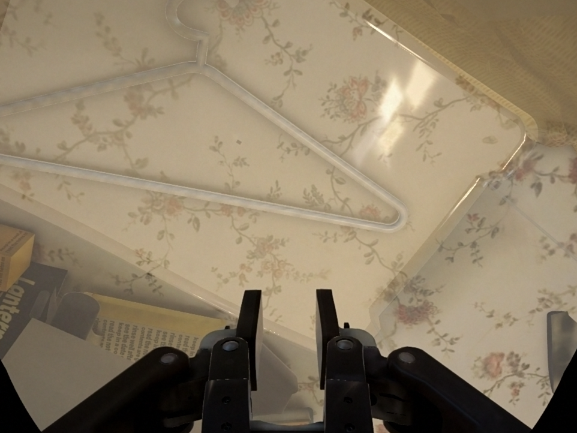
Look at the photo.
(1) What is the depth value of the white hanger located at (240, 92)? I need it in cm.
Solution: Roughly 38.3 centimeters from the viewpoint.
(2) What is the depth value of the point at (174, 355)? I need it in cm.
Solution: Roughly 14.2 centimeters from the viewpoint.
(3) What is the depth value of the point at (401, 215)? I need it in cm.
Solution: Roughly 43.6 centimeters from the viewpoint.
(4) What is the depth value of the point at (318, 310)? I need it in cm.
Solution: Roughly 17.3 centimeters from the viewpoint.
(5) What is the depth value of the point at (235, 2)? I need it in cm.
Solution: Roughly 34.0 centimeters from the viewpoint.
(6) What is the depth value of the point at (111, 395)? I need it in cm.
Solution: Roughly 12.6 centimeters from the viewpoint.
